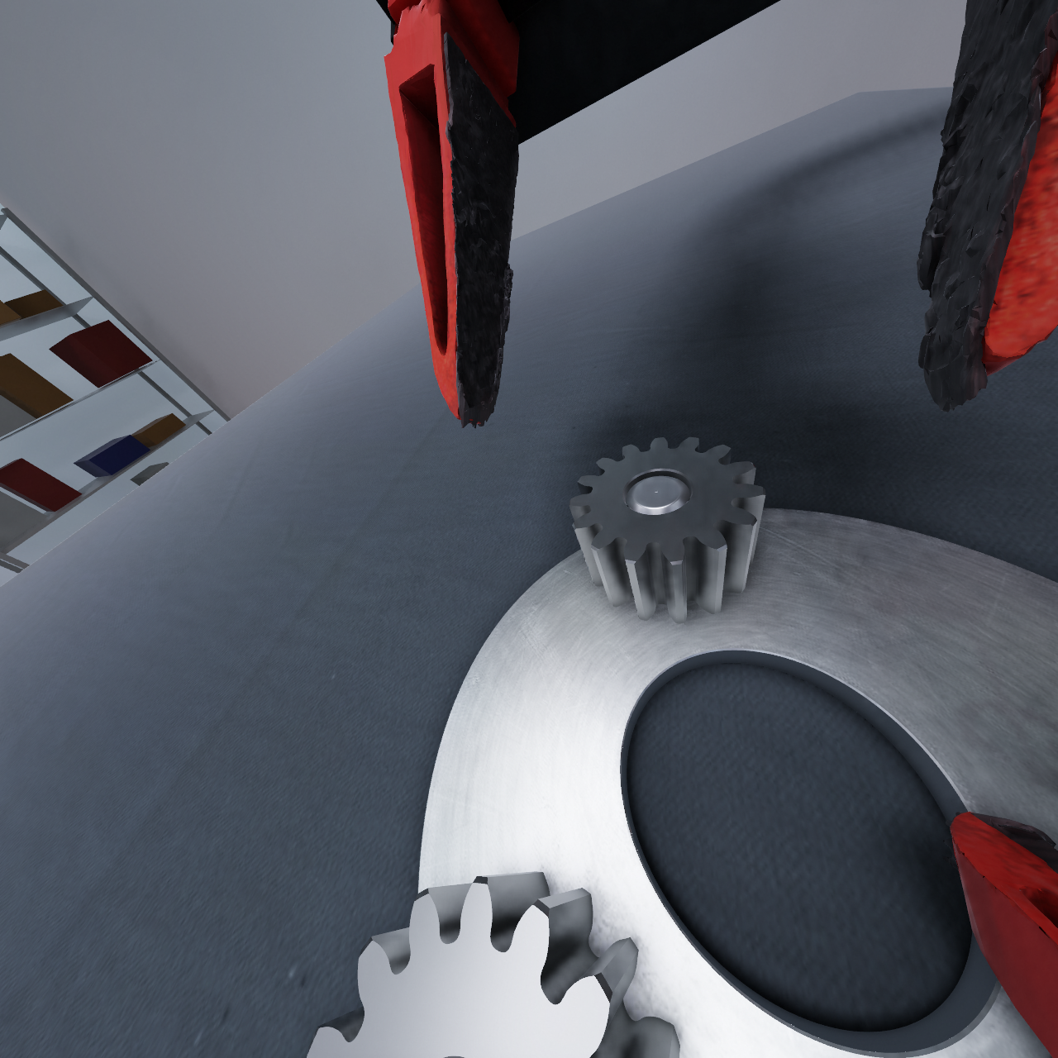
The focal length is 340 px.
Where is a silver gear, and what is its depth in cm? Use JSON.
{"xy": [717, 540], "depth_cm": 6.6}
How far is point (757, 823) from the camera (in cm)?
6.3
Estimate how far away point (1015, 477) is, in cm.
8.8
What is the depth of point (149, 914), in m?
0.088
